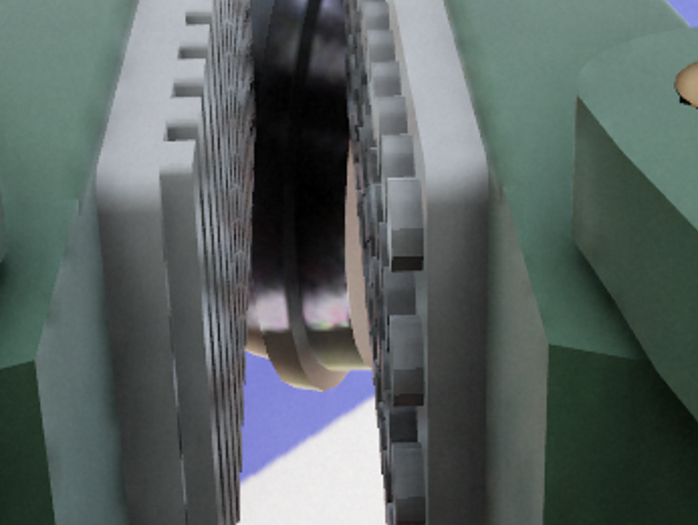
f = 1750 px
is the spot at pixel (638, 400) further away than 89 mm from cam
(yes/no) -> No.
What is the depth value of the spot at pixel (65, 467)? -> About 46 mm.
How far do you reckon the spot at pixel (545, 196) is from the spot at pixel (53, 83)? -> About 19 mm.
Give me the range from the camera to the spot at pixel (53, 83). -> About 60 mm.
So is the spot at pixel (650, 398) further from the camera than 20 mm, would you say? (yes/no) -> Yes.
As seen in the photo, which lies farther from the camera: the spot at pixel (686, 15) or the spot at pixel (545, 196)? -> The spot at pixel (686, 15).
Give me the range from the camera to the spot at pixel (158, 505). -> About 60 mm.
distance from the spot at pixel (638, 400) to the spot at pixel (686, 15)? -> About 194 mm.
